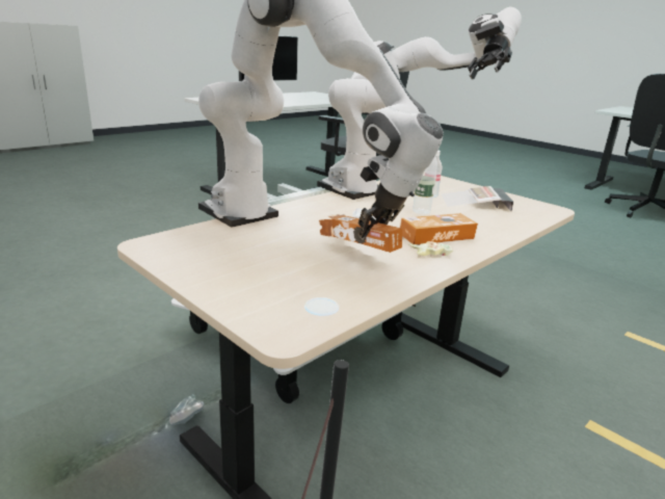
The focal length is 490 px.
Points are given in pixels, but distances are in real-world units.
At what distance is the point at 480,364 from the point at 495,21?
4.309ft

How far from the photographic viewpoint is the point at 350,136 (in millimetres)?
1746

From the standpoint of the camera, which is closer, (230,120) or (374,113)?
(374,113)

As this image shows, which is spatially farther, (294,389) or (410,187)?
(294,389)

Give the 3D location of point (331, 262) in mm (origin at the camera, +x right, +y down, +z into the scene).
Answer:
(-1, 34, 1274)

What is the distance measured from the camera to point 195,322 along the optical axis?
2.140 m

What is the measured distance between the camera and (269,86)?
1366 millimetres

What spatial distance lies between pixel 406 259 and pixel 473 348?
100.0 cm

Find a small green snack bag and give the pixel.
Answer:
(446, 247)

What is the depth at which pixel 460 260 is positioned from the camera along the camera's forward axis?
1.330 m

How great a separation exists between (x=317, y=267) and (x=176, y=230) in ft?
1.513

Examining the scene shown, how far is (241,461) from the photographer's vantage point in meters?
1.358

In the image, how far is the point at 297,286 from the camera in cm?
114.3

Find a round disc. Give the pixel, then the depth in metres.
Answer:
(311, 305), 1.064 metres

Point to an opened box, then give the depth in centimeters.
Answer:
[387,237], 120.8 centimeters

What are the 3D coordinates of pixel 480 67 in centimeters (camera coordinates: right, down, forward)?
(51.8, -63.8, 172.3)

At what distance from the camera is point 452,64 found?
6.363 feet

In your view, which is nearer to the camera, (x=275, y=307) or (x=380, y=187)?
(x=275, y=307)

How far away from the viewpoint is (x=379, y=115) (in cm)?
109.0

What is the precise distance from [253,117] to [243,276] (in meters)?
0.498
